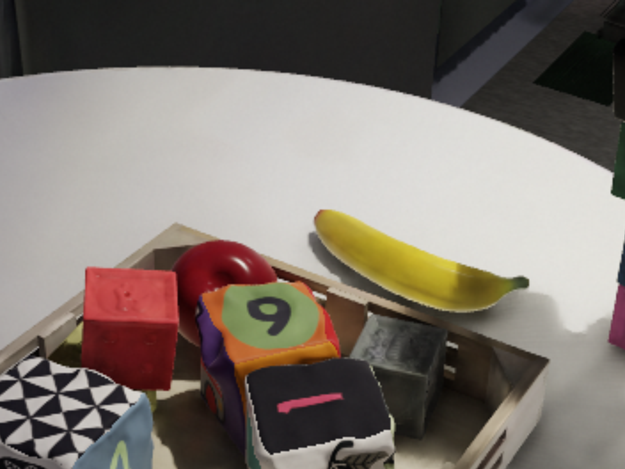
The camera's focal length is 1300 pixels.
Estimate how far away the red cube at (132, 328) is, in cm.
73.9
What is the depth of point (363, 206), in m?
1.088
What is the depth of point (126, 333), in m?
0.763
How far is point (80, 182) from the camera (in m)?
1.076
